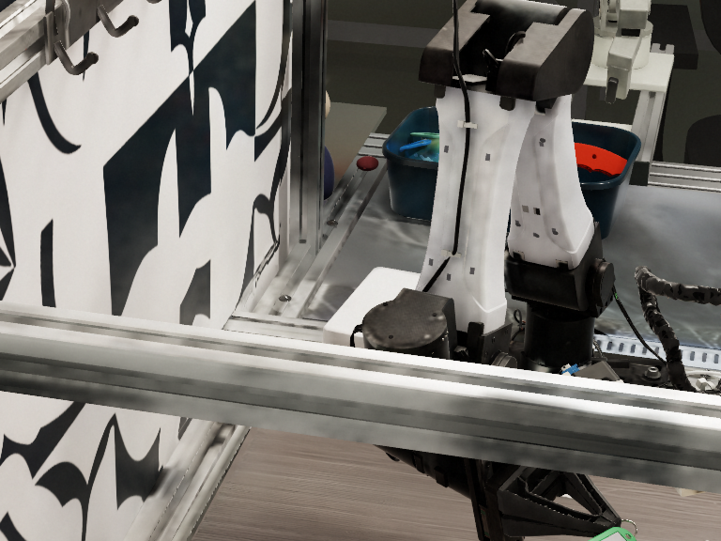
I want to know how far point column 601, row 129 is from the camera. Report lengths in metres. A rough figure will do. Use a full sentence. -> Relative to the camera, point column 601, row 129 sits at a depth of 2.0m.
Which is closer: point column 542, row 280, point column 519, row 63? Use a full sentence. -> Of point column 519, row 63 and point column 542, row 280, the one nearer the lens is point column 519, row 63.
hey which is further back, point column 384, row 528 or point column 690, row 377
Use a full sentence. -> Between point column 384, row 528 and point column 690, row 377, the more distant from the lens is point column 690, row 377.
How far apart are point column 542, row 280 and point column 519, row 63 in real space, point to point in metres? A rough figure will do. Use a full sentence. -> A string stretched from point column 542, row 280 to point column 519, row 63 would measure 0.3m.
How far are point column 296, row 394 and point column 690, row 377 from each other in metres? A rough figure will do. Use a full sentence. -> Measured in 3D, the distance from point column 296, row 394 to point column 690, row 377 is 0.9m.
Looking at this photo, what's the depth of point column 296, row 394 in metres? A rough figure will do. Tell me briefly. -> Point column 296, row 394 is at a depth of 0.7m.
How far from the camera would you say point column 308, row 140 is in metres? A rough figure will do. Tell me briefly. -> Point column 308, row 140 sits 1.8m from the camera.
